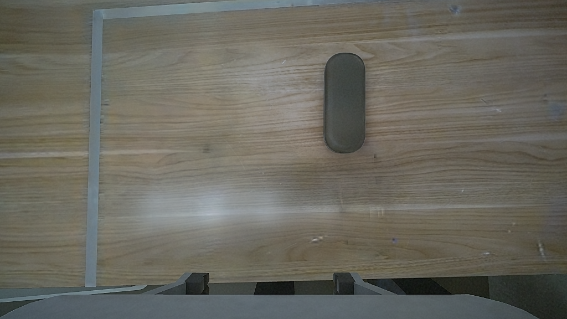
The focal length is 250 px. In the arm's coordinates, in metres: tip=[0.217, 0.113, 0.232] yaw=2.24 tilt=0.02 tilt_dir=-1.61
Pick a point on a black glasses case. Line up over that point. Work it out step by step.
Black glasses case: pixel (341, 128)
Spot straight below the gripper: (281, 216)
Offset right in the image ≈ 0.093 m
Offset up in the image ≈ 0.140 m
Image right, in the arm's axes = (cos(yaw), sin(yaw)) = (cos(2.24), sin(2.24)) = (-0.620, 0.784)
Image up, in the arm's axes = (-sin(yaw), cos(yaw)) = (-0.784, -0.620)
Move = offset right · image right + offset up · image up = 0.093 · (-0.620, 0.784) + 0.140 · (-0.784, -0.620) = (-0.167, -0.014) m
New position = tip + move = (0.217, 0.113) + (-0.167, -0.014) = (0.050, 0.099) m
Length of the move = √((-0.167)² + (-0.014)²) = 0.168 m
Lined up already (within 0.02 m)? 0.168 ≥ 0.02, so no
